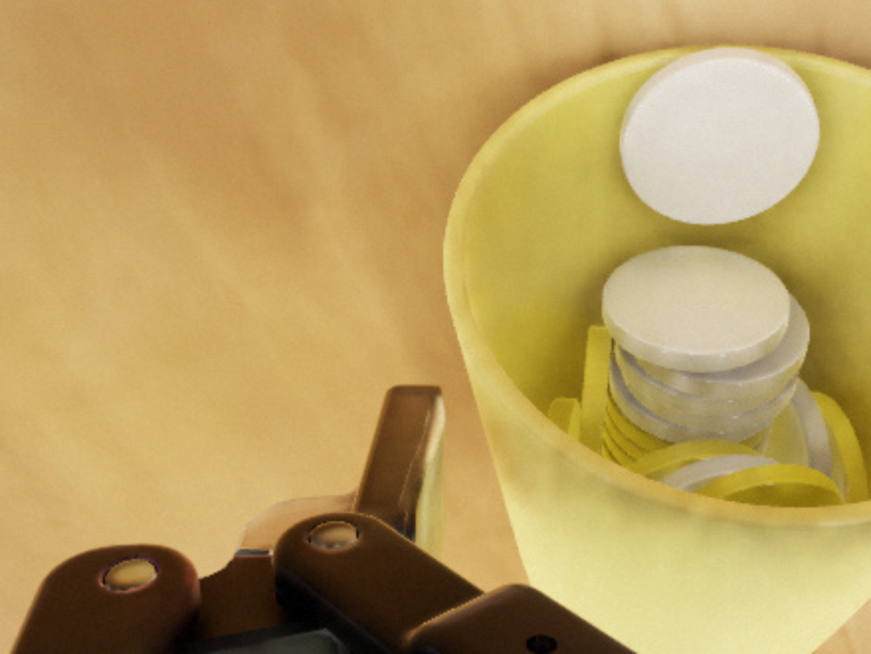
**The yellow disc at (596, 357): how far in front of the fingers, along the direction the hand points in inches? Just the number.**
0.4

**Determine how far the end effector tips are from the white disc at (733, 137). In inches, please. Just the number.**
1.5

**How far left or right should I steer the arm to line up with the yellow disc at (596, 357) in inches? Just the number. Count right as positive.**
-0.8

**What lateral and vertical jog brings the TCP onto the line toward the spot at pixel (307, 177) in inches? Just the number. Positive means right and up.**
(-2.6, +1.1)

